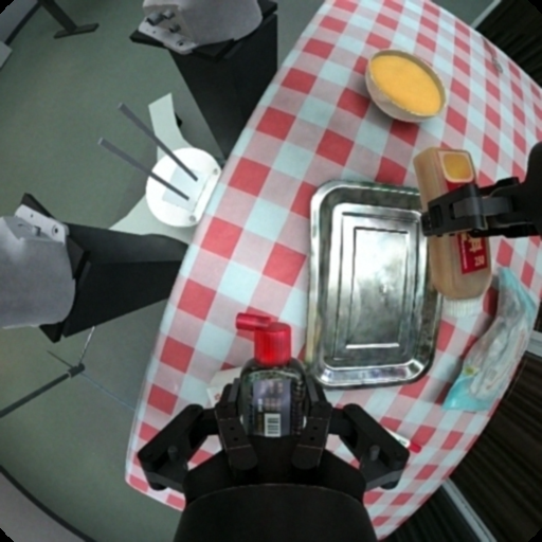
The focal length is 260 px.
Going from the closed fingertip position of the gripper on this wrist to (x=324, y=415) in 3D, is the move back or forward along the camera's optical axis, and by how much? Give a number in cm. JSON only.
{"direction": "back", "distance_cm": 5.2}

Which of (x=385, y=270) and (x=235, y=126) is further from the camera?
(x=235, y=126)

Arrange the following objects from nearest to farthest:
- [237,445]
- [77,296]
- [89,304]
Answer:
[237,445] < [77,296] < [89,304]

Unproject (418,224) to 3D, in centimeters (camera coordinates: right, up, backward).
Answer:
(19.1, 5.9, -29.1)

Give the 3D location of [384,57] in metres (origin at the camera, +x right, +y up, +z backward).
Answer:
(0.155, 0.290, -0.241)

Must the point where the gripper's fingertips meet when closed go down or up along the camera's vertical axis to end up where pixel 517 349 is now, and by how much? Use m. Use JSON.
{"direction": "down", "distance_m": 0.030}

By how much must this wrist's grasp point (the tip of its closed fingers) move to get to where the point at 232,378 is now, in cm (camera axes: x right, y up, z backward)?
(-4.5, -2.8, -8.5)

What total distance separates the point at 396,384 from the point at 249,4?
0.570 m

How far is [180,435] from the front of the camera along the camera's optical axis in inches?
4.44

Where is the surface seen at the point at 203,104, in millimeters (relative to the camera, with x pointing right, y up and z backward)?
(-155, 384, -494)

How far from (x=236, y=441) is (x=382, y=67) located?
1.350 feet

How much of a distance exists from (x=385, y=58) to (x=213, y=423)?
44.0 cm

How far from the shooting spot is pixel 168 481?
0.087 m

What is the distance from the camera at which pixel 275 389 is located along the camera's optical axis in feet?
0.530

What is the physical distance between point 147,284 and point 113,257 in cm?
17.6

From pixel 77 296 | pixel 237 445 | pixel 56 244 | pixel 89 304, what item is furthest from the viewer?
pixel 89 304

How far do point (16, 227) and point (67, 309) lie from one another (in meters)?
0.148

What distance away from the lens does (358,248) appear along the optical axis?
295mm

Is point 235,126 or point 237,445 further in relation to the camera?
point 235,126

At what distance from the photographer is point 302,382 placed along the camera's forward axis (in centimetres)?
16.2

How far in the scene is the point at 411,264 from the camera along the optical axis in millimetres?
293

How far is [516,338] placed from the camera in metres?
0.254

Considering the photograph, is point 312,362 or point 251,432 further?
point 312,362

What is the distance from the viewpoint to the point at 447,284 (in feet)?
0.610

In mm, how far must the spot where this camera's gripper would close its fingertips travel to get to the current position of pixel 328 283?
152

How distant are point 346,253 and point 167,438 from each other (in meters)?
0.259

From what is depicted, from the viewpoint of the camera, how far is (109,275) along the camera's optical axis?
371 millimetres
